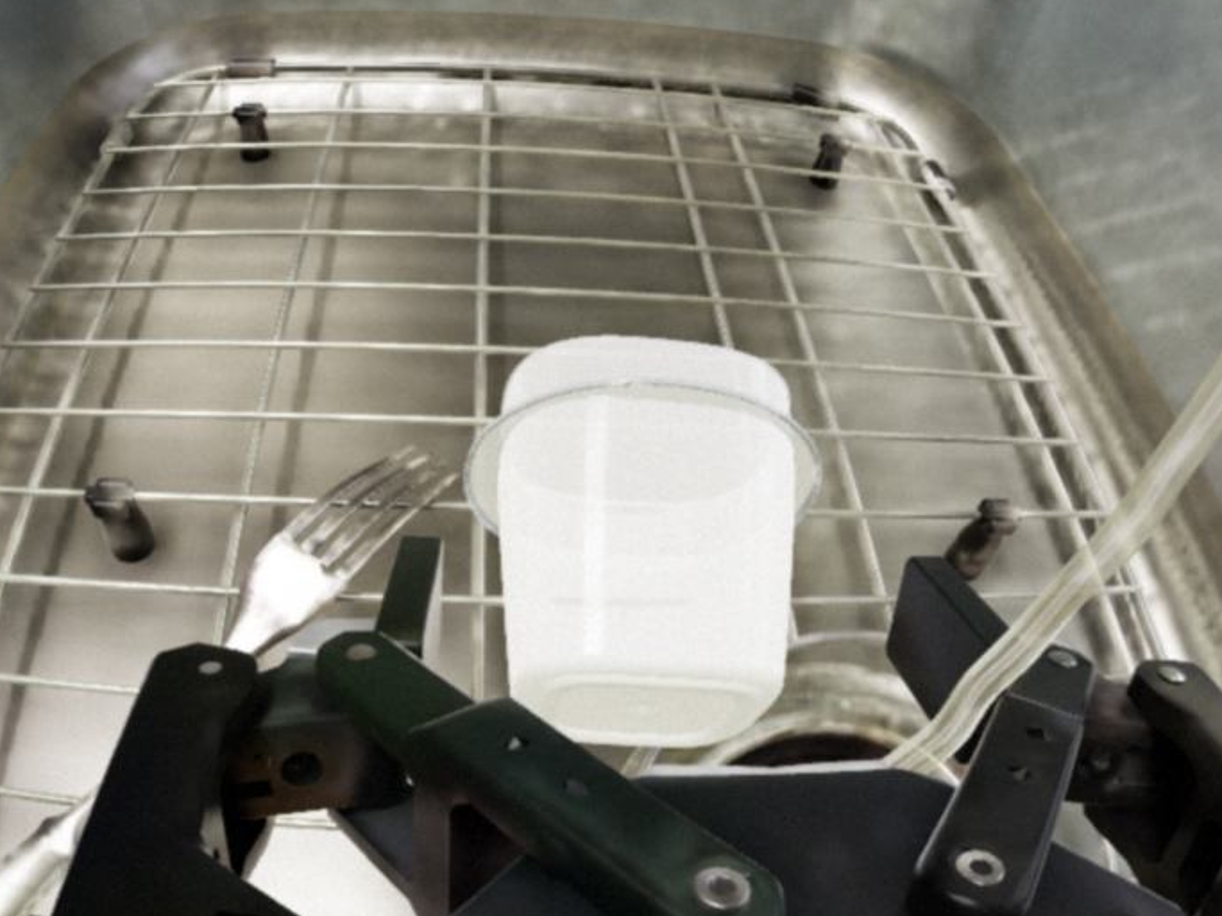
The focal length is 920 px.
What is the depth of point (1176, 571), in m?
0.224
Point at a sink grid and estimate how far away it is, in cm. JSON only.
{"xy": [986, 534], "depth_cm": 23.0}
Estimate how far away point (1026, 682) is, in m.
0.110
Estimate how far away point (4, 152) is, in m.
0.274
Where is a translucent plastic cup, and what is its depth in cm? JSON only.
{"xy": [589, 514], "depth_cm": 15.7}
